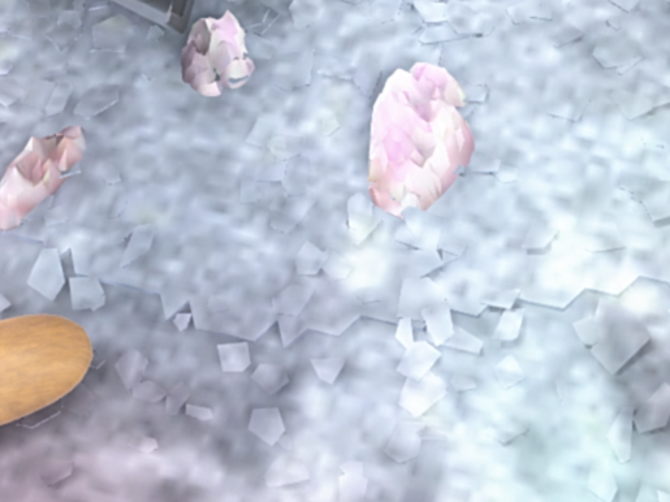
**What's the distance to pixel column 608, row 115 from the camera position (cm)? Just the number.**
47.1

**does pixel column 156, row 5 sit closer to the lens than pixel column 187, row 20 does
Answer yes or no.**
Yes

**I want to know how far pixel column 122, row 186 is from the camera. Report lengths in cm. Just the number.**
47.4

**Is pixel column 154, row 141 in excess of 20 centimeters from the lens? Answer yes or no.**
Yes

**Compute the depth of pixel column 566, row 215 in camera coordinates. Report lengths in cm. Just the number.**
45.7

